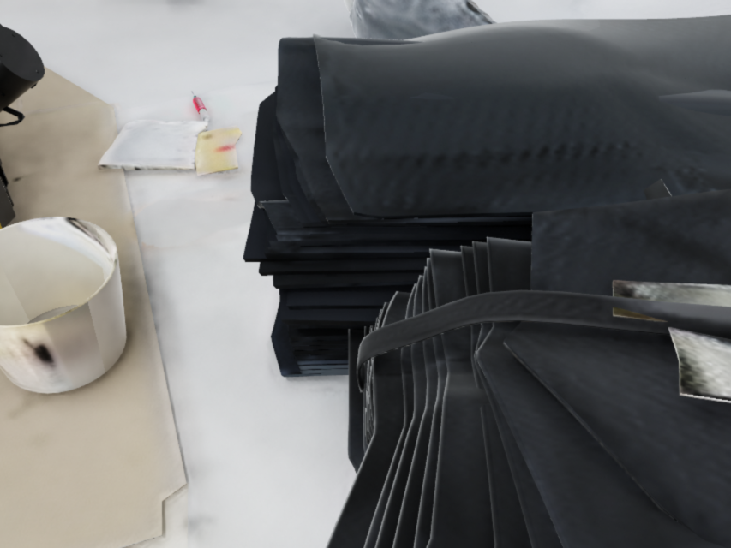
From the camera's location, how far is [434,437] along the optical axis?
29.5 centimetres

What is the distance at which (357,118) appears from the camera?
0.46 metres

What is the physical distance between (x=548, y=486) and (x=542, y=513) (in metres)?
0.01

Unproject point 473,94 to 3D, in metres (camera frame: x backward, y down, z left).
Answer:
(-0.479, -0.121, -0.072)

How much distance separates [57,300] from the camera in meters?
0.57

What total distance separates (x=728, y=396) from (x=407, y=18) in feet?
2.39

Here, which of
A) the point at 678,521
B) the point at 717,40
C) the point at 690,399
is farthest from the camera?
the point at 717,40

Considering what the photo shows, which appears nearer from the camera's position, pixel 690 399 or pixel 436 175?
pixel 690 399

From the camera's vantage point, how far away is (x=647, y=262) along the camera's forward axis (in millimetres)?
372

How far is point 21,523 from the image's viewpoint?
0.44 metres

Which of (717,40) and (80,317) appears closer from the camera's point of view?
(80,317)

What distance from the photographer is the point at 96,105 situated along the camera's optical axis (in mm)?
817

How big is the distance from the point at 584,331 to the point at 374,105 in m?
0.21

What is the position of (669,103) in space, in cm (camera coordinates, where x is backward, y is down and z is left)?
(-48.8, -11.7, -20.7)

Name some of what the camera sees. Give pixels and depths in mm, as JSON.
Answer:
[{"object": "small cream cup", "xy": [24, 318], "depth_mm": 558}, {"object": "white packet", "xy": [177, 137], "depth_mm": 766}]

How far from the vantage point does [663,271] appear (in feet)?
1.20

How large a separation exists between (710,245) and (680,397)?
5.07 inches

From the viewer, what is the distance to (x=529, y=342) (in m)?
0.32
